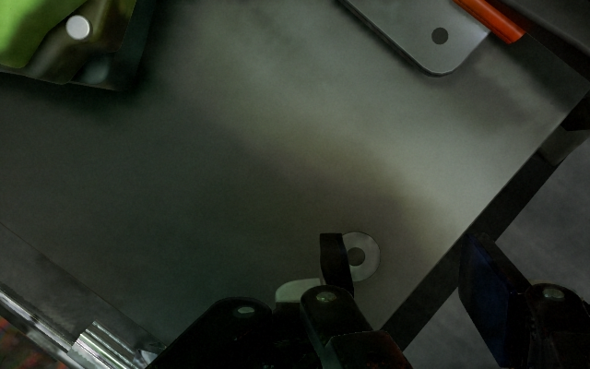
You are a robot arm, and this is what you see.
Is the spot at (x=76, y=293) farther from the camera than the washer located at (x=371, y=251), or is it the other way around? The spot at (x=76, y=293)
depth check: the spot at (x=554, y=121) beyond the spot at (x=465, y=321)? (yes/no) No
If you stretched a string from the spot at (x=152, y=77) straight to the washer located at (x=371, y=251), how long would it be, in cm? About 10.7 cm
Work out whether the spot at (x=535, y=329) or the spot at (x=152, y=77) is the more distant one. The spot at (x=152, y=77)
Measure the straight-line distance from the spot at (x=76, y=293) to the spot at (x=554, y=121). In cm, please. About 105.1 cm
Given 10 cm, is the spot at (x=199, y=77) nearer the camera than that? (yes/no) No
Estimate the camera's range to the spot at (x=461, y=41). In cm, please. About 19.2 cm
